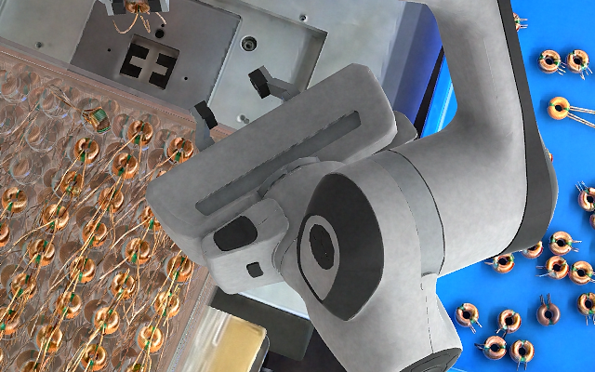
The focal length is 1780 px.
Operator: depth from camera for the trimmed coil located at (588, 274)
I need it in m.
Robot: 1.65 m
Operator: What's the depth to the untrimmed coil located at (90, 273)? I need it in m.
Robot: 1.44 m
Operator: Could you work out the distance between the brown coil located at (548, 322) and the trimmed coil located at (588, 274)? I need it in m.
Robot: 0.06 m
